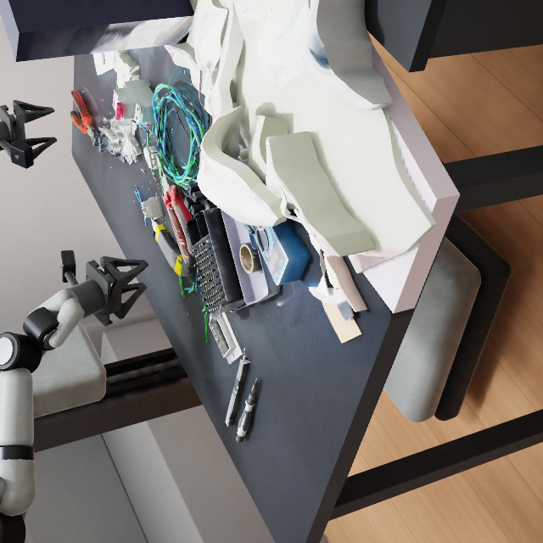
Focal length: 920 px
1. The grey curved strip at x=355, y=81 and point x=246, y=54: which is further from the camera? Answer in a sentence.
As for the grey curved strip at x=355, y=81 and point x=246, y=54, the farther away is point x=246, y=54.
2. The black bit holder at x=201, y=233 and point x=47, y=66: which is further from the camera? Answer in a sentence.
As for the black bit holder at x=201, y=233 and point x=47, y=66, the farther away is point x=47, y=66.
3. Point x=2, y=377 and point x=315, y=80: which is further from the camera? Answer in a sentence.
As for point x=2, y=377 and point x=315, y=80, the farther away is point x=2, y=377.
